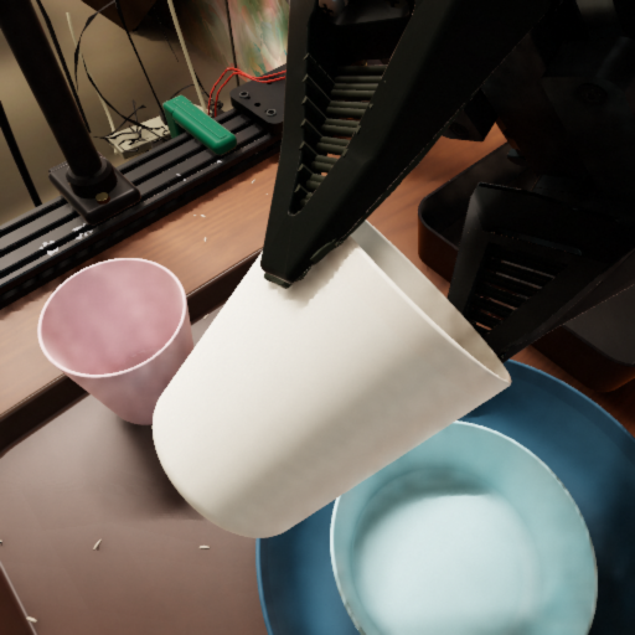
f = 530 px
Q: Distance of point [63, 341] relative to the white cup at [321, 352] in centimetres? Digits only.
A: 22.2
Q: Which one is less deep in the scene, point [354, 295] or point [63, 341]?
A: point [354, 295]
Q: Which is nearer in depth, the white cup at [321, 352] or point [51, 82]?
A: white cup at [321, 352]
